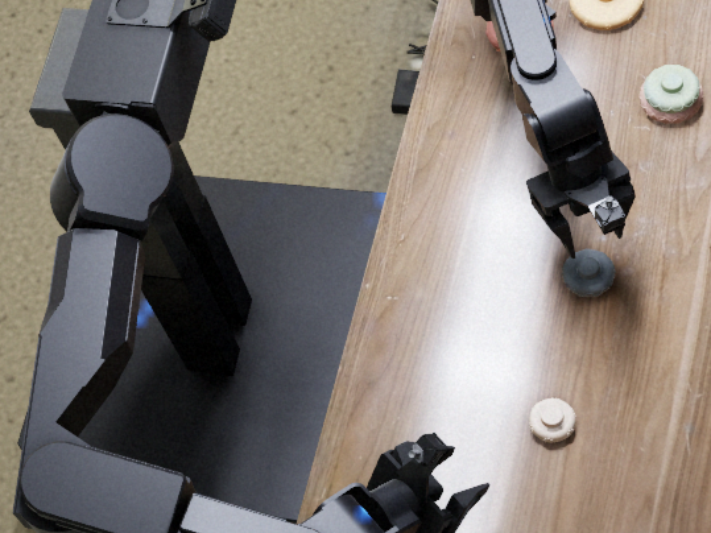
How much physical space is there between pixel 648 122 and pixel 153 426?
3.328ft

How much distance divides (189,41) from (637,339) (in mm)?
626

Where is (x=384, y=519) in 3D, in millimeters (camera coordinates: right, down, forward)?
(30, 260, 1590)

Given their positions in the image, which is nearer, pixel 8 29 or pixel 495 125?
pixel 495 125

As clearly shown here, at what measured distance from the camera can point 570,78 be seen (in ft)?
5.575

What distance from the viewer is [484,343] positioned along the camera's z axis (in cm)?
184.4

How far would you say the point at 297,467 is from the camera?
247.3 centimetres

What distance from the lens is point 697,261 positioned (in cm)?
185.5

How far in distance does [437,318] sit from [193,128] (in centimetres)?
135.5

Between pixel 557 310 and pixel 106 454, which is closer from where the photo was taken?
pixel 106 454

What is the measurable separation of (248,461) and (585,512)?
34.33 inches

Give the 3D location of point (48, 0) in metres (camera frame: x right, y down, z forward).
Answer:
(-0.661, -0.572, 3.319)

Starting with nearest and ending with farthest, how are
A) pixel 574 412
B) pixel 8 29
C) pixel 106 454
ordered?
pixel 106 454, pixel 574 412, pixel 8 29

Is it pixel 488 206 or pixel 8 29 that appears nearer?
pixel 488 206

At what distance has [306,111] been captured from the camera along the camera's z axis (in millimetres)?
3088

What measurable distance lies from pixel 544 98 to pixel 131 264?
0.482 meters

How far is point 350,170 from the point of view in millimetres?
3009

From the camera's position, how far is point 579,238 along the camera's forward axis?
1.892m

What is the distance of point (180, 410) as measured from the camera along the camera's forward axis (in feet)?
8.363

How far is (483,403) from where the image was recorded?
180.9 centimetres

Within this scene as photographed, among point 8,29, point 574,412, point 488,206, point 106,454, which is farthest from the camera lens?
point 8,29

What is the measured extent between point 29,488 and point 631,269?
0.763m

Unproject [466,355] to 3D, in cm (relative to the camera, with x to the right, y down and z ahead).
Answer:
(13.1, 10.6, 184.0)
